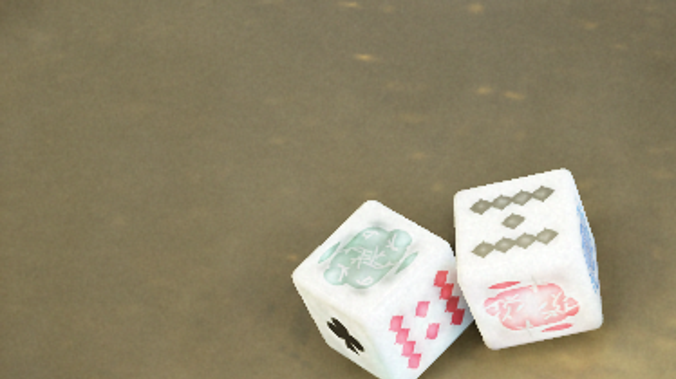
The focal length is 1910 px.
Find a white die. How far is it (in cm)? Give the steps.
Pixel: (384, 282)
Endpoints: (330, 236), (444, 350)
Span in the image = sqrt((444 - 330)^2 + (350 - 236)^2) = 161 px
True span ≈ 2.1 cm
Distance from the camera = focal length * true span / span in the image = 1910 * 2.1 / 161 = 24.9 cm
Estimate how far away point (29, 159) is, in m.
0.300
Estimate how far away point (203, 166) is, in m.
0.290
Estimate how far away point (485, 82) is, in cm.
28.8
